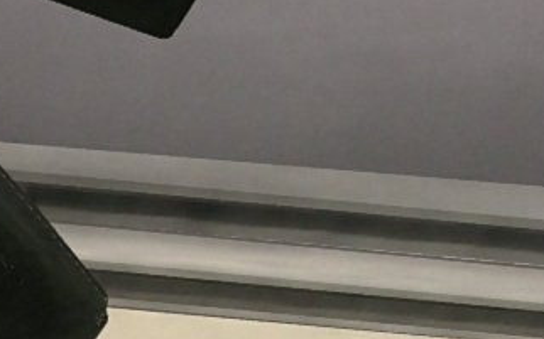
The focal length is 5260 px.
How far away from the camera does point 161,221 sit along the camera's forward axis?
107.2 cm

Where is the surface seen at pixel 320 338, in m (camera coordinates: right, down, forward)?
(0.009, 0.032, 1.006)

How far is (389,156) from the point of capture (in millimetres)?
1071

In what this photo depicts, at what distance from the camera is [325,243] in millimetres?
1078

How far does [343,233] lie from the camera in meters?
1.078

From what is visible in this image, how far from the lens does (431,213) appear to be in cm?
107.4

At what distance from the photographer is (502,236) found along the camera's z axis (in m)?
1.084

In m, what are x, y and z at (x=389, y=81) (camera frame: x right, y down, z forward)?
(0.023, -0.018, 1.050)

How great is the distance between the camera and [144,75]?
1046mm

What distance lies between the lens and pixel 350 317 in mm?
1038

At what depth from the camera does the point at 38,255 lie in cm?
55.7

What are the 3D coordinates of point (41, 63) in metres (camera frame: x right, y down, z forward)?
(-0.046, -0.021, 1.041)
